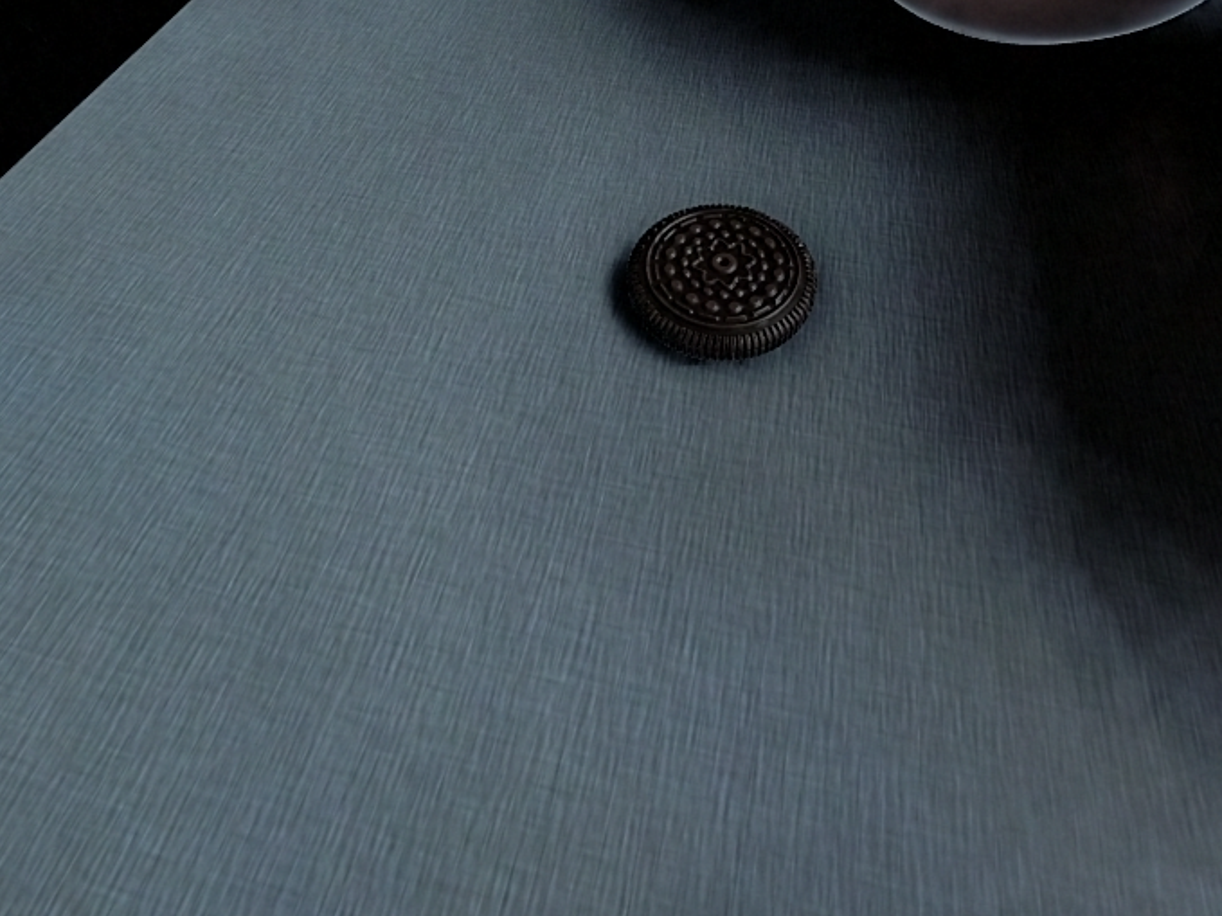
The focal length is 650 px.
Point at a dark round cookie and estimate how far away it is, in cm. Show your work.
Location: (713, 272)
Edges: (626, 282), (816, 282)
Size in the image = 816 - 626 = 190 px
Physical size: about 4.3 cm
Depth = focal length * physical size / size in the image = 650 * 4.3 / 190 = 14.7 cm
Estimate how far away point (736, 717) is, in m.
0.11
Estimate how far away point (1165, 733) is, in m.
0.11
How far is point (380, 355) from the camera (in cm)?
14.6
